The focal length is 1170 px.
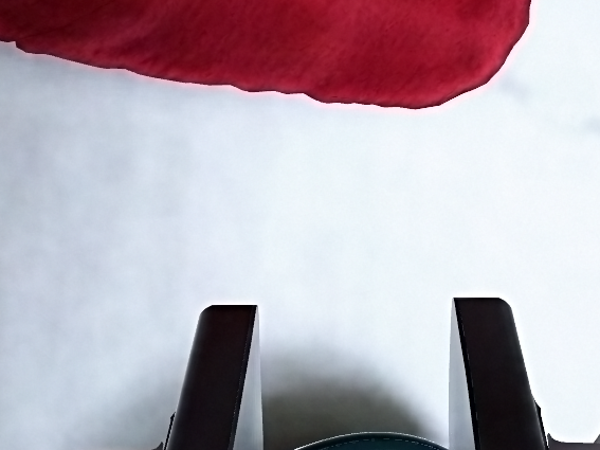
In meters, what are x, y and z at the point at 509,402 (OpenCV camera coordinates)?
(0.021, 0.017, 0.115)

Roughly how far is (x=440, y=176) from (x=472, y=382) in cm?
18.5

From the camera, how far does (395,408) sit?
0.30 m

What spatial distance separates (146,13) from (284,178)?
7.6cm

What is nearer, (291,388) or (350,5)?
(350,5)

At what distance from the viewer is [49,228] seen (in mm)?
241

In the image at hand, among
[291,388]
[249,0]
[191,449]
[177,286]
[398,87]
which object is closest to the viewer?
[191,449]

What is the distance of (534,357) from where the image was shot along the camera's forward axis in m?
0.33

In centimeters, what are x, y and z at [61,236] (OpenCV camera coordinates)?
(-4.8, 0.2, 24.3)

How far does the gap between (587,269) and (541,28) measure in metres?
0.07

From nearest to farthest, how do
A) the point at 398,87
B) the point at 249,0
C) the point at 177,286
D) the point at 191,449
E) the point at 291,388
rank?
the point at 191,449 < the point at 249,0 < the point at 398,87 < the point at 177,286 < the point at 291,388

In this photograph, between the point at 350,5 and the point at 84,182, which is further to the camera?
the point at 84,182

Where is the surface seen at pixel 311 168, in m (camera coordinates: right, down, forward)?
(0.003, -0.013, 0.277)

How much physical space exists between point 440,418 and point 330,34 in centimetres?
13.1

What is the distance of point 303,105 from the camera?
0.894 feet

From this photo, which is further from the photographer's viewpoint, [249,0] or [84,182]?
[84,182]

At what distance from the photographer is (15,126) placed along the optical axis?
234mm

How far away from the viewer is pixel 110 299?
25.2 cm

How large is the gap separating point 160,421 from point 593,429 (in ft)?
0.49

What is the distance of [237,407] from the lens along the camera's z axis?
0.12m

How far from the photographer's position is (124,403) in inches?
10.15

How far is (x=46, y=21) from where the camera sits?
19.7cm
